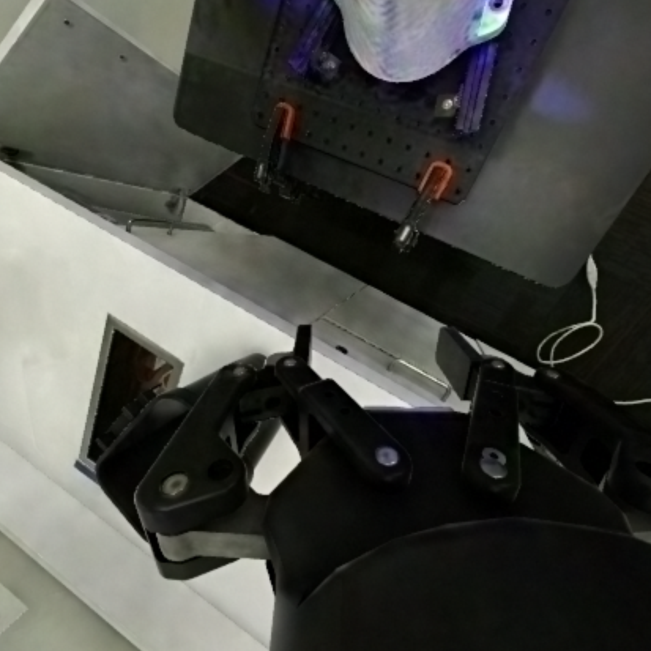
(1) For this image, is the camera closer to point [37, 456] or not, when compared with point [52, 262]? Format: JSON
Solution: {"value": false}
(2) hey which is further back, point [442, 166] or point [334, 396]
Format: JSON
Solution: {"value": "point [442, 166]"}
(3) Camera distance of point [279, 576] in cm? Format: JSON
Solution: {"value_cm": 6.0}
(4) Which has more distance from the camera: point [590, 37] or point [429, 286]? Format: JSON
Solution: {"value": "point [429, 286]"}
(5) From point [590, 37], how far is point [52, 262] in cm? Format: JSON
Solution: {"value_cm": 79.6}
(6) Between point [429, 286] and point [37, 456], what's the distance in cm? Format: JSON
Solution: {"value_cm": 121.8}
